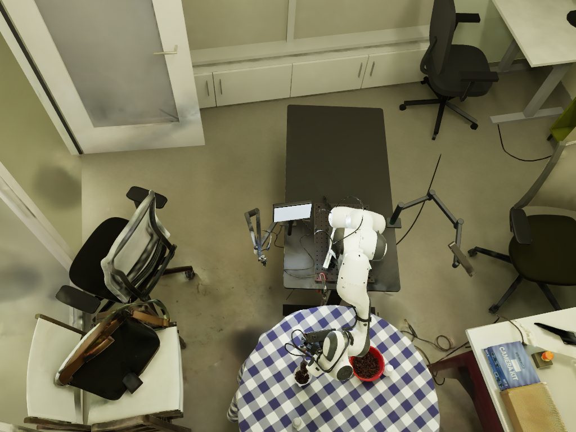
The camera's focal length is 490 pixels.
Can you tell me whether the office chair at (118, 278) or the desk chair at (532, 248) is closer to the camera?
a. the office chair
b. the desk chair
a

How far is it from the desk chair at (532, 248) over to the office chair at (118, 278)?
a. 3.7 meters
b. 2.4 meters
b

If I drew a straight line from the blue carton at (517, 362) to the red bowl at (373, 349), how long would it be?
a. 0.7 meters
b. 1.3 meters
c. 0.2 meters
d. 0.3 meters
a

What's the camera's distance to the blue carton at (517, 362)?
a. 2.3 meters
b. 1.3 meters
a

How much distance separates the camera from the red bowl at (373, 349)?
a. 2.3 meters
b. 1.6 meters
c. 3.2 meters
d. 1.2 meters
a

